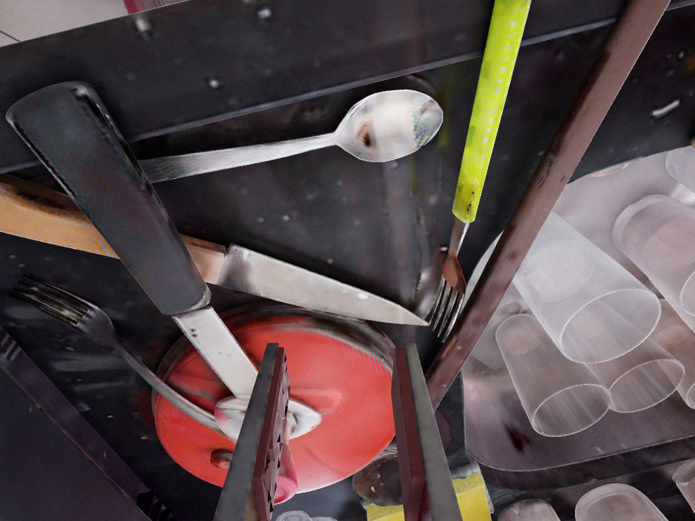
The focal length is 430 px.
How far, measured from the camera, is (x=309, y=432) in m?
0.27

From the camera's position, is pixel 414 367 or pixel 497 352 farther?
pixel 497 352

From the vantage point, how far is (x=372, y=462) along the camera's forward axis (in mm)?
346

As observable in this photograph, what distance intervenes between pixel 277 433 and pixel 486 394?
0.43 m

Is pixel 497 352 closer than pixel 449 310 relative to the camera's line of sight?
No

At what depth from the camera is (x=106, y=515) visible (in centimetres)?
24.1

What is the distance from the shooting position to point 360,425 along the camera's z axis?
280 millimetres

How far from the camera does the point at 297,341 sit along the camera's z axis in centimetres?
24.1

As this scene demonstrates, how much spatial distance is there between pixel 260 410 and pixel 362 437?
195 millimetres

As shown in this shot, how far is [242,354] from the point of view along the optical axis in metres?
0.22

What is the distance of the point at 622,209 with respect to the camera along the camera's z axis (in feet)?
1.28

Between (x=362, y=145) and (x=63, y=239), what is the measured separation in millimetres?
146

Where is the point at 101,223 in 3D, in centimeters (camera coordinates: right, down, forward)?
(-10.0, -1.5, 17.3)

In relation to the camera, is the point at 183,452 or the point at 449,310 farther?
the point at 183,452

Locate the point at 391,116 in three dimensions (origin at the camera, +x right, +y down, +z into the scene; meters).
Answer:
(0.020, -0.067, 0.198)

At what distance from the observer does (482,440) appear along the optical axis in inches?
17.38
